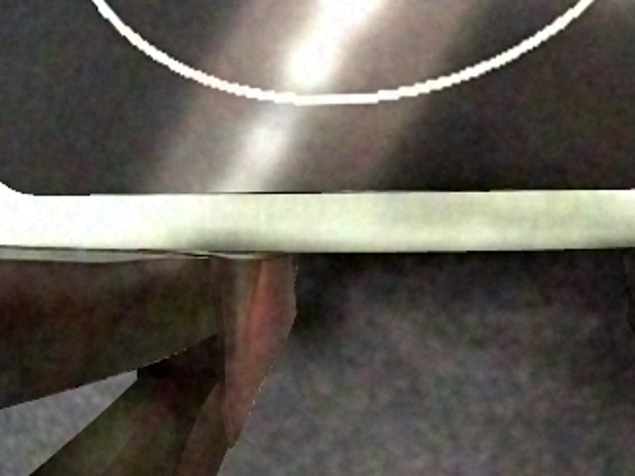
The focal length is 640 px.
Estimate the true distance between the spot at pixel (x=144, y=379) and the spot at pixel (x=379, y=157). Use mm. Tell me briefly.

Going straight from the spot at pixel (x=144, y=379) to the spot at pixel (x=379, y=157) covers 42 mm.

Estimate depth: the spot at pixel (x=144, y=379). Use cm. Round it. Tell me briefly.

The spot at pixel (x=144, y=379) sits 8 cm from the camera.

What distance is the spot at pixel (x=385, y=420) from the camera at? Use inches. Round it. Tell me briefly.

From where the picture was taken, the spot at pixel (x=385, y=420) is about 5 in away.

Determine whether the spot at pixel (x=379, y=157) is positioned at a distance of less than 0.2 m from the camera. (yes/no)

yes

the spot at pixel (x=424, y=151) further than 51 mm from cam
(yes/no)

yes

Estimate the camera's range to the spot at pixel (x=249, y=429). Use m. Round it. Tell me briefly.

The camera is separated from the spot at pixel (x=249, y=429) by 0.13 m.

